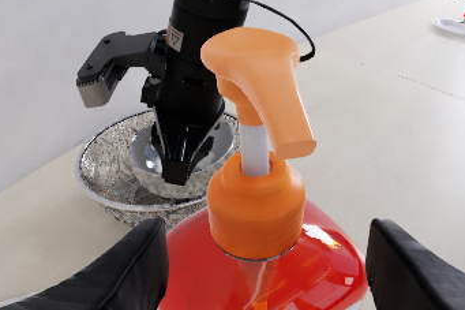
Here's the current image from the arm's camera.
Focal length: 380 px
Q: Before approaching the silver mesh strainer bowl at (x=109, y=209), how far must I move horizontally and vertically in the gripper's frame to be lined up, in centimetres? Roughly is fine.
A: left 17 centimetres / down 11 centimetres
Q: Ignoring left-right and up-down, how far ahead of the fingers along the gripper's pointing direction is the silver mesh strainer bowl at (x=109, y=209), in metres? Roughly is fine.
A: 0.21 metres
